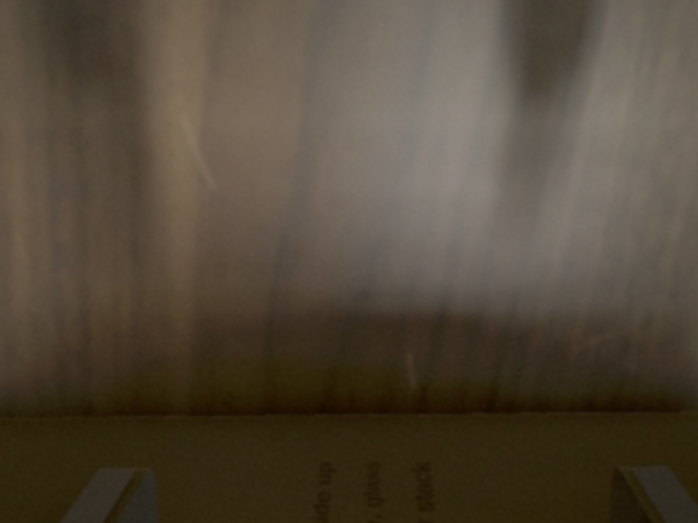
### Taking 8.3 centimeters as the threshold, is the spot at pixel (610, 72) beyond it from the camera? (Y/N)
Y.

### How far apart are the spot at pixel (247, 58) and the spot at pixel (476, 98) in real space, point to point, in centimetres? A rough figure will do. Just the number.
4

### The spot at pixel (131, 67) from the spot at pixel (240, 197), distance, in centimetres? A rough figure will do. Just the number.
3

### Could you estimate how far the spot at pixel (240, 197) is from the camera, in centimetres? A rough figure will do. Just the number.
20

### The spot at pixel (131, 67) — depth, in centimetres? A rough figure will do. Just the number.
19

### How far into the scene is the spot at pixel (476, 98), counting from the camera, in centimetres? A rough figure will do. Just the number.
20

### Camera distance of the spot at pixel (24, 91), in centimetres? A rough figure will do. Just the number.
20

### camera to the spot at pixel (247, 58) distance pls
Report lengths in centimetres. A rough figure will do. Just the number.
19

